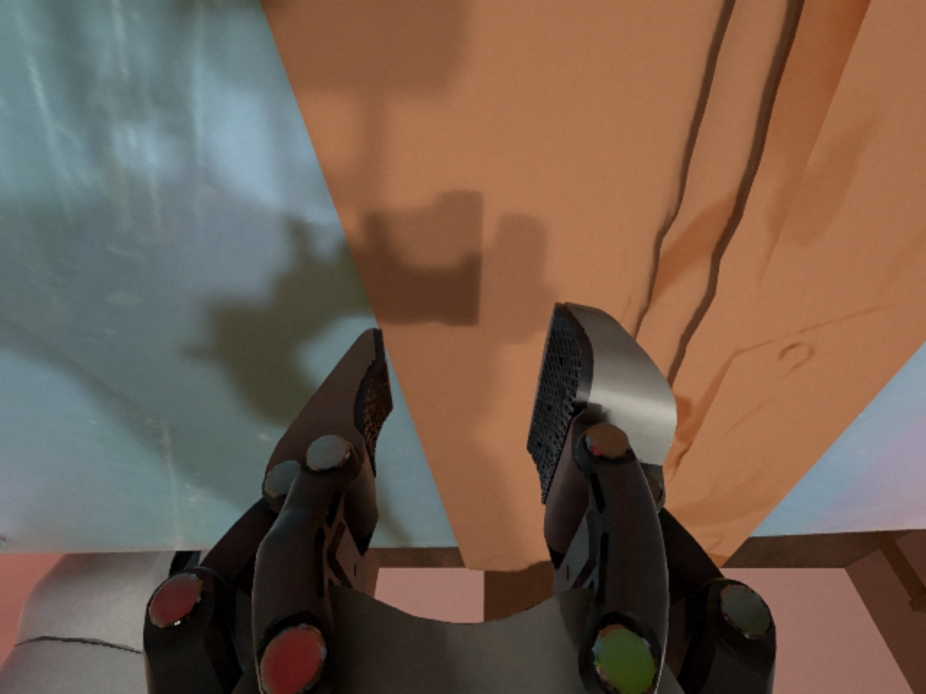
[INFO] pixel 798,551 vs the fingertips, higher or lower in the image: lower
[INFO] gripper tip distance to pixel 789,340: 6 in
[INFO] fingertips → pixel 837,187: 5 in
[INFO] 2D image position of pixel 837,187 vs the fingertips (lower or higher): higher
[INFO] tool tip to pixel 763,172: 4 in
